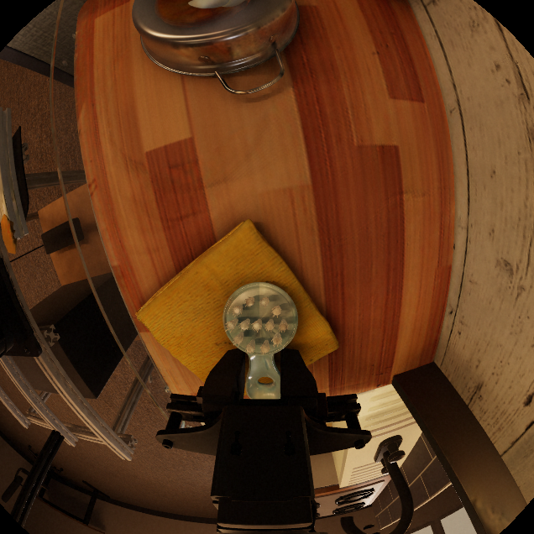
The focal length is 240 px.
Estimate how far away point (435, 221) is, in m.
0.131
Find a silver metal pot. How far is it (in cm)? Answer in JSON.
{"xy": [253, 39], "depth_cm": 7.3}
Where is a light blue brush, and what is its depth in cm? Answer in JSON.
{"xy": [265, 333], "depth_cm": 12.6}
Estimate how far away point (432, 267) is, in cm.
14.4
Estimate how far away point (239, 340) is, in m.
0.114
